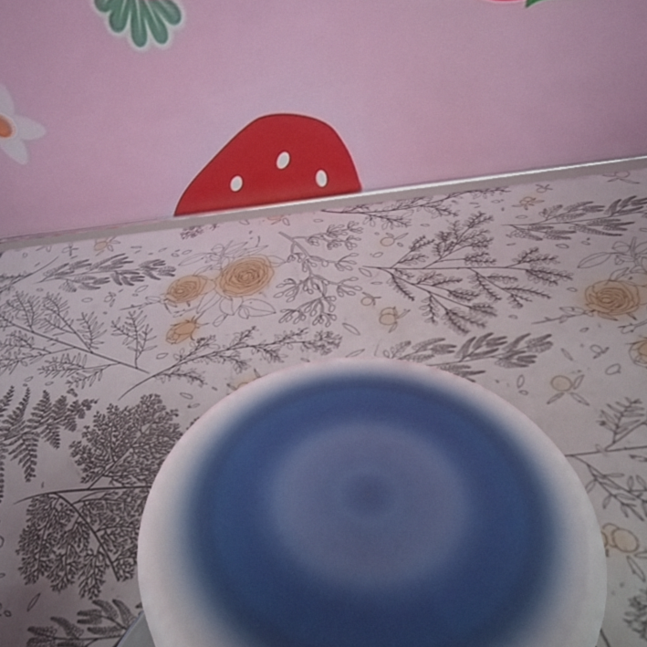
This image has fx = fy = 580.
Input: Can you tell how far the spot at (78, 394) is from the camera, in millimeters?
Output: 345 mm
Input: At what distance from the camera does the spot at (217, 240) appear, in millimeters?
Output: 422 mm
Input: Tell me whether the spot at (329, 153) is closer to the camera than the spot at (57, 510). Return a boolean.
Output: false
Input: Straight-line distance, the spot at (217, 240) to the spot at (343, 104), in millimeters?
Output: 133 mm
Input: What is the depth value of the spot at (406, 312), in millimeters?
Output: 334 mm
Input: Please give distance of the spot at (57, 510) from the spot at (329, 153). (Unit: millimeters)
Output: 300 mm
